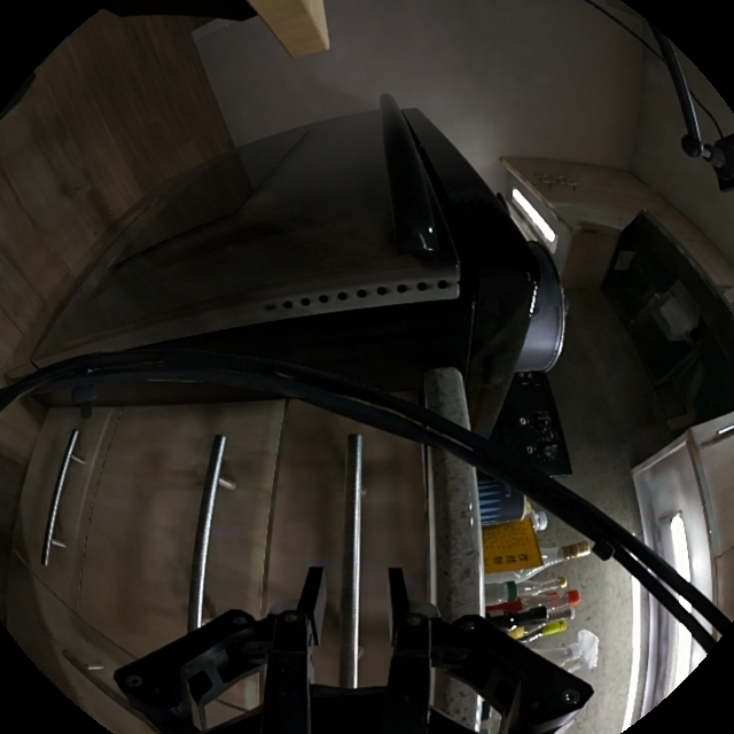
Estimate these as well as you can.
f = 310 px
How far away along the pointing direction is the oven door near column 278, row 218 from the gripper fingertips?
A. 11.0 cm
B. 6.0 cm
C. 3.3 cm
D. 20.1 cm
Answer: A
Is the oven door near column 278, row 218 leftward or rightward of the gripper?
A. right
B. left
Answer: B
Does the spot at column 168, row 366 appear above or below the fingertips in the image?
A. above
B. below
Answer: A
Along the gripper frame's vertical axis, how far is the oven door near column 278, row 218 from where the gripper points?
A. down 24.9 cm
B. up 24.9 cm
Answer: B
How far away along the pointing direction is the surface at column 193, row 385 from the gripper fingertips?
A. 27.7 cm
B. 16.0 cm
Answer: B
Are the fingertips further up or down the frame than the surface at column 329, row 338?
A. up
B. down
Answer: B
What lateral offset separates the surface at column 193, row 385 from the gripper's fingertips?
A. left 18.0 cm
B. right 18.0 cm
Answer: A
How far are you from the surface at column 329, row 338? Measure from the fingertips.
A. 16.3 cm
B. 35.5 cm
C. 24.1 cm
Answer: A
